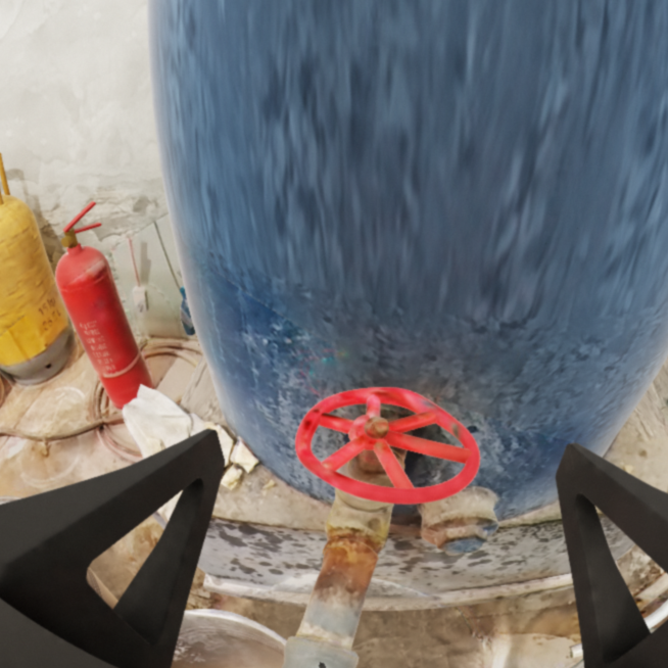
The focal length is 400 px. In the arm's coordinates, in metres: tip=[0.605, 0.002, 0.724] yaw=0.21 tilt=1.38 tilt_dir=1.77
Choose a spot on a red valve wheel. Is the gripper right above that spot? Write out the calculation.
Red valve wheel: at (306, 429)
Spot straight below the gripper: (366, 663)
Error right in the image ≈ -0.035 m
Error up in the image ≈ 0.043 m
Image right, in the arm's axes = (cos(yaw), sin(yaw)) = (cos(0.21), sin(0.21)) = (0.978, 0.208)
Image up, in the arm's axes = (-sin(yaw), cos(yaw)) = (-0.208, 0.978)
Move = error right · image right + error up · image up = -0.035 · (0.978, 0.208) + 0.043 · (-0.208, 0.978) = (-0.043, 0.035) m
Goal = tip + move = (0.605, 0.002) + (-0.043, 0.035) = (0.562, 0.037) m
Distance to move = √((-0.043)² + 0.035²) = 0.055 m
Lined up (within 0.02 m)? 0.055 ≥ 0.02, so no
